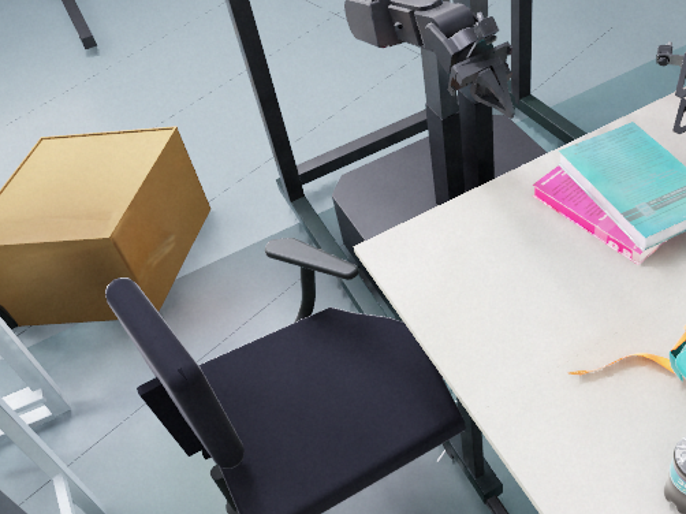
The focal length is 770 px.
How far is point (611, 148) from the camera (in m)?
1.39
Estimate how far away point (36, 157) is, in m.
2.28
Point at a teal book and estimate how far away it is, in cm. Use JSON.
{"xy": [600, 163], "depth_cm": 136.1}
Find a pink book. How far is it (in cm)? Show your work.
Pixel: (552, 194)
Edge pixels: (541, 177), (648, 256)
Size in the image = √((648 − 541)² + (256 − 177)²) = 133 px
Physical size ≈ 23.9 cm
Distance = focal length × physical size / size in the image = 770 × 23.9 / 133 = 138.4 cm
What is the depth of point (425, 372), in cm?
149.1
